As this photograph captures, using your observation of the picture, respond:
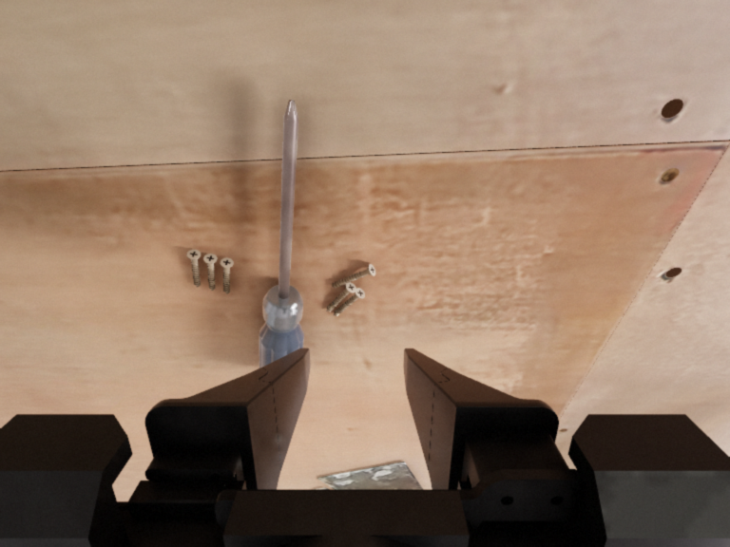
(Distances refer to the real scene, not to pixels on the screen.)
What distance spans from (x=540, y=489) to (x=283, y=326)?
0.531ft

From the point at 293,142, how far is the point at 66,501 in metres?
0.131

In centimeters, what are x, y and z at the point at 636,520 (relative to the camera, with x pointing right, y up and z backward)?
(5.8, -5.3, -8.9)

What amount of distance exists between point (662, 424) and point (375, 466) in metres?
0.380

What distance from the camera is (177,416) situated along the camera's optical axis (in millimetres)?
115

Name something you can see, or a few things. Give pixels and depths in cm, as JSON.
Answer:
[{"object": "blue handled screwdriver", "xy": [272, 348], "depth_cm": 24.8}]

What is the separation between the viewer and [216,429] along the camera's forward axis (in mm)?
117

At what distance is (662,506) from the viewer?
90mm

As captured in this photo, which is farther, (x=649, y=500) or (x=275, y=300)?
(x=275, y=300)

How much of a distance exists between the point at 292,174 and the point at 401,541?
138 mm

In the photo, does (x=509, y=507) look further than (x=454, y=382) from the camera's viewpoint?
No

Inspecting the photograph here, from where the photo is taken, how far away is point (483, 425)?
0.116 meters

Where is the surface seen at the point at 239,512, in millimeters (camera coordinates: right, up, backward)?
(-26, -49, -86)

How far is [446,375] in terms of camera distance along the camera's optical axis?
0.142 metres

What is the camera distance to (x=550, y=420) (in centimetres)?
11.5

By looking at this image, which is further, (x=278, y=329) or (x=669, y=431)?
(x=278, y=329)

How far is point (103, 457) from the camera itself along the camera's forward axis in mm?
96

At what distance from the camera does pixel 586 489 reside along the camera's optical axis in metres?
0.096
